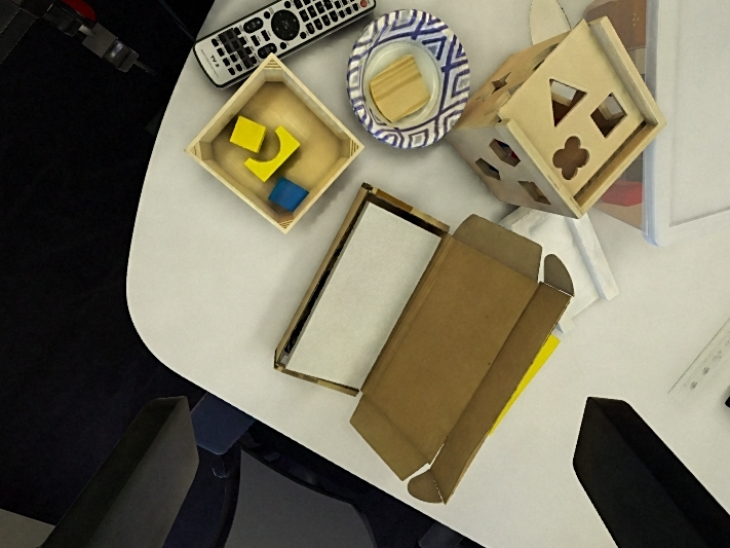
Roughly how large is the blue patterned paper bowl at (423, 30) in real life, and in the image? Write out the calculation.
Actual size ≈ 15.1 cm
Edge pixels: (346, 79), (470, 79)
Apparent size = 470 - 346 = 124 px
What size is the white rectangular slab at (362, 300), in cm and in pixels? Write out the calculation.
Actual size ≈ 22.9 cm
Edge pixels: (323, 379), (403, 219)
Apparent size = √((403 - 323)² + (379 - 219)²) = 179 px
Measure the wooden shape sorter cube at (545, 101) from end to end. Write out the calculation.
Actual size ≈ 19.3 cm
Edge pixels: (503, 62), (622, 172)
Apparent size = √((622 - 503)² + (172 - 62)²) = 162 px
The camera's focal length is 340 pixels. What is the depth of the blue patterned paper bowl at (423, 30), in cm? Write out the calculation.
Distance = focal length × actual size / apparent size = 340 × 15.1 / 124 = 41.4 cm
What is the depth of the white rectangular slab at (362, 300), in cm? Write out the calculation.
Distance = focal length × actual size / apparent size = 340 × 22.9 / 179 = 43.5 cm
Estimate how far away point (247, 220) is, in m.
0.428
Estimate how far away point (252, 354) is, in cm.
46.7
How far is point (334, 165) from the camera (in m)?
0.432
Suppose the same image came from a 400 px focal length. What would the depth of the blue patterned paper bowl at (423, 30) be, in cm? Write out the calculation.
Distance = focal length × actual size / apparent size = 400 × 15.1 / 124 = 48.7 cm
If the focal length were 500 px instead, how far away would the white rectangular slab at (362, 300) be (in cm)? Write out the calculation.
Distance = focal length × actual size / apparent size = 500 × 22.9 / 179 = 64.0 cm
